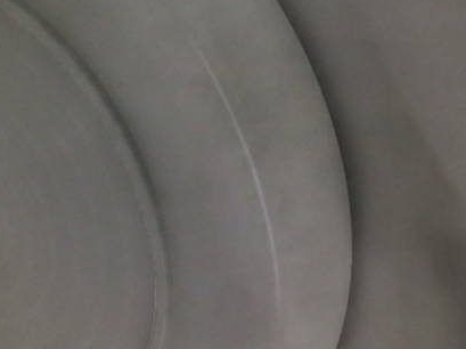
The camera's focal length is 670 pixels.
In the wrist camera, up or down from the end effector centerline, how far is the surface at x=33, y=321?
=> down 30 mm
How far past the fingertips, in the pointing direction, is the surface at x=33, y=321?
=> 41 mm
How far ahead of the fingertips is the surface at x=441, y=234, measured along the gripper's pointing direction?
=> 13 mm
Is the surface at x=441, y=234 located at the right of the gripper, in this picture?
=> yes
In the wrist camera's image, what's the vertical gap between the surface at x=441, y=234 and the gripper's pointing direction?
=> up 6 mm
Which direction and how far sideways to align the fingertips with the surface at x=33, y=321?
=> left 44 mm
